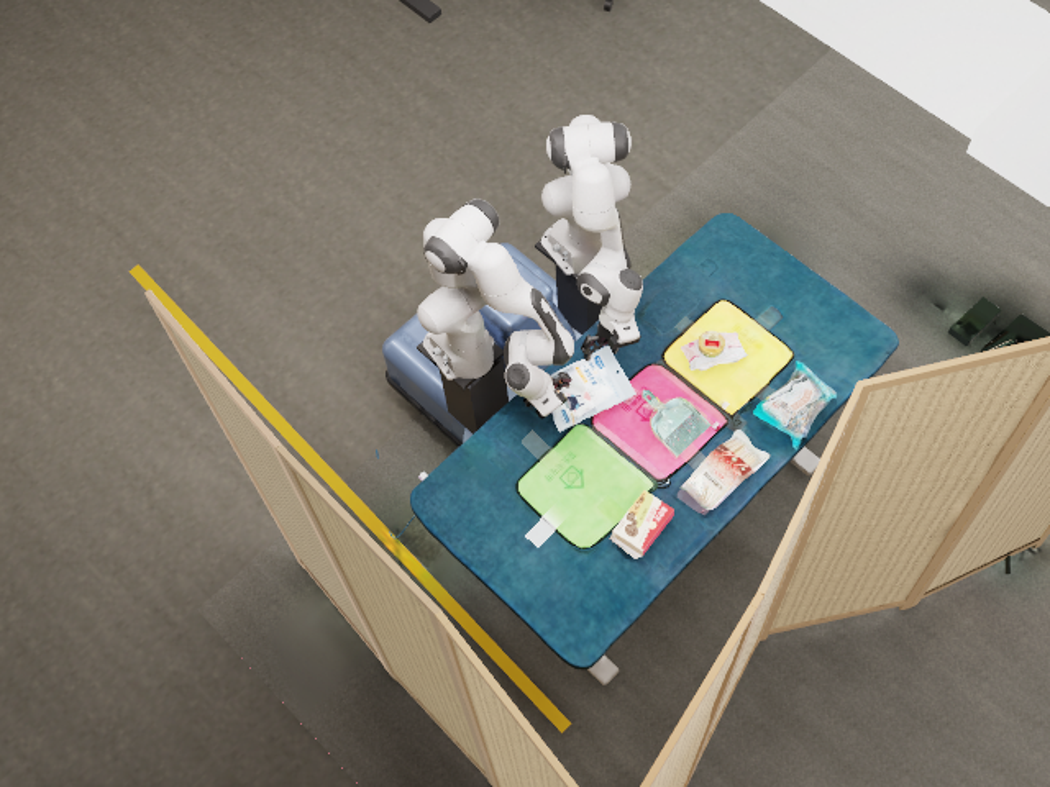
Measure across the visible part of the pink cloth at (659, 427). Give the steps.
Real size ≈ 29.0 cm
Edges: (625, 400), (702, 463)
Apparent size = √((702 - 625)² + (463 - 400)²) = 99 px
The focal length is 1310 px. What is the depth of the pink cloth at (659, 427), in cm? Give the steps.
Depth = focal length · real size / apparent size = 1310 · 29.0 / 99 = 383.7 cm
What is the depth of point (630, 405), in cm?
379.2
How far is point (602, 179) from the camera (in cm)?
335.6
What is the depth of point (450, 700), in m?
3.378
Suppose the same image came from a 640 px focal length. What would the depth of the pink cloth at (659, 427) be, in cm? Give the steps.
Depth = focal length · real size / apparent size = 640 · 29.0 / 99 = 187.5 cm
